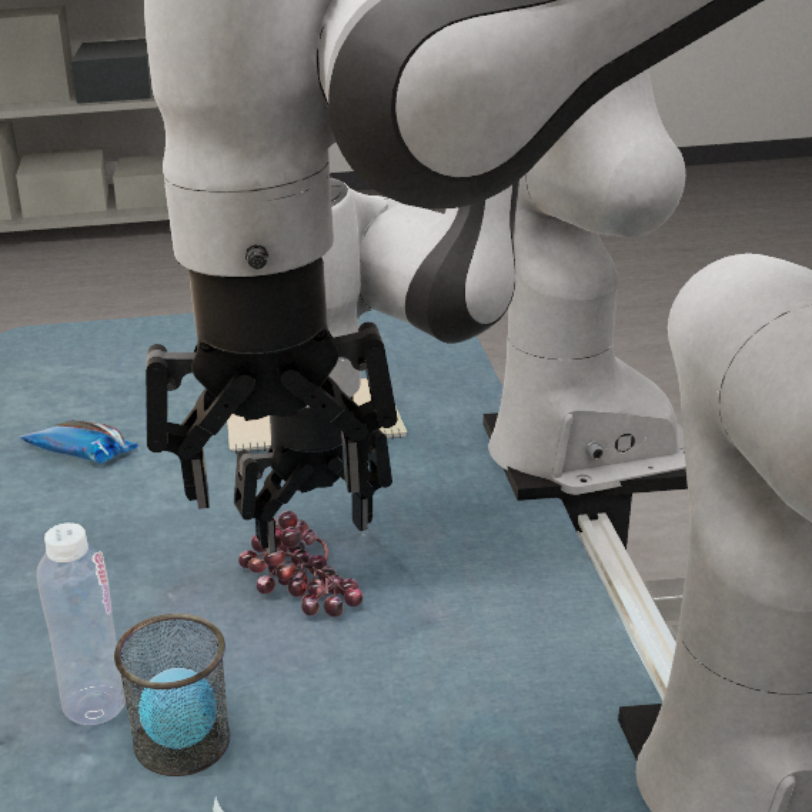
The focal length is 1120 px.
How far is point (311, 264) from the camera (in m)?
0.599
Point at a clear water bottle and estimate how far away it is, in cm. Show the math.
Location: (79, 682)
Edge pixels: (50, 642), (114, 629)
Size in pixels = sqrt((114 - 50)^2 + (642 - 629)^2) = 65 px
Real size ≈ 5.2 cm
Distance from the camera = focal length * real size / size in pixels = 1120 * 5.2 / 65 = 89.6 cm
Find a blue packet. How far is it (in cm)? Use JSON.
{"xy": [93, 447], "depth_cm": 132.4}
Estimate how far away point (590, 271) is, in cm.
113.5
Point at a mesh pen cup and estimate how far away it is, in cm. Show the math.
Location: (167, 758)
Edge pixels: (167, 613), (175, 775)
Size in pixels = sqrt((175 - 167)^2 + (775 - 613)^2) = 162 px
Real size ≈ 12.5 cm
Distance from the camera = focal length * real size / size in pixels = 1120 * 12.5 / 162 = 86.4 cm
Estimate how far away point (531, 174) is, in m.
1.095
